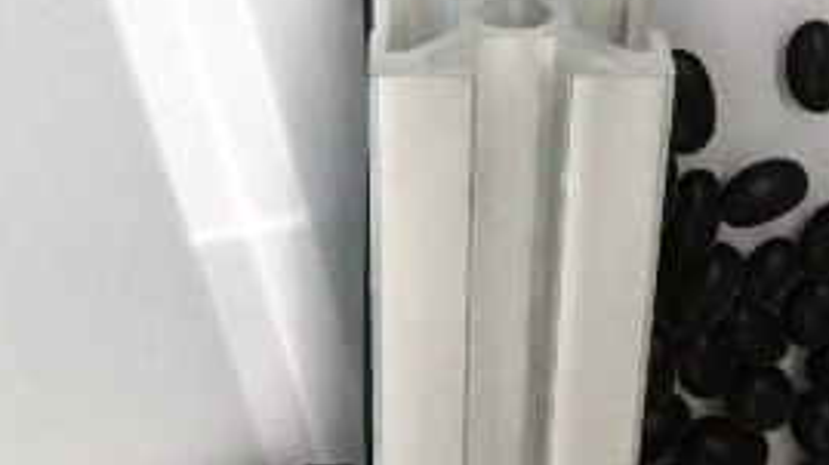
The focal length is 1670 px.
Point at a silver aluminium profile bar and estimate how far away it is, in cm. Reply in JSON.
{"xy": [473, 66], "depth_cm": 11.2}
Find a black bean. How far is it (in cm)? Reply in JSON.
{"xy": [818, 435], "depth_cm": 14.8}
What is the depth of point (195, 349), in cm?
14.9
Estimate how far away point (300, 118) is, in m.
0.136
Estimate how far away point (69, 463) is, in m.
0.156
